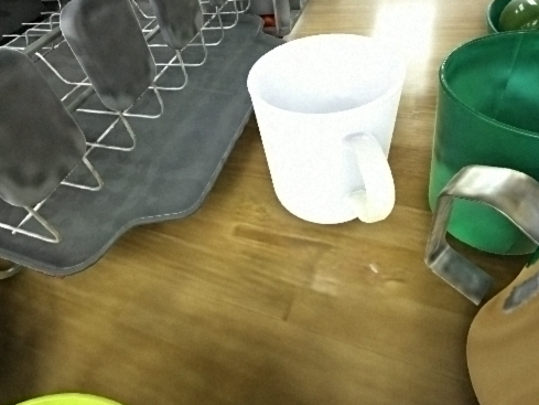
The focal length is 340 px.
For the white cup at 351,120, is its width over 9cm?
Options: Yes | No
No

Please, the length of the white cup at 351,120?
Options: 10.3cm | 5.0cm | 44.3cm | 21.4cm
10.3cm

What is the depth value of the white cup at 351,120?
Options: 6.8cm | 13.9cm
13.9cm

